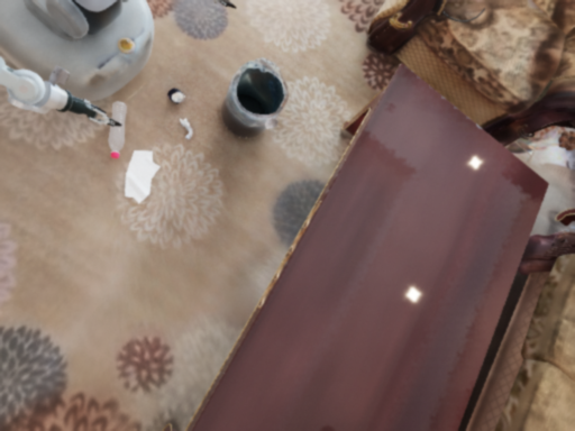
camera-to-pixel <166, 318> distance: 1.7 metres
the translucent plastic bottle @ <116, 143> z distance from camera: 1.7 metres
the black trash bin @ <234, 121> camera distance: 1.8 metres
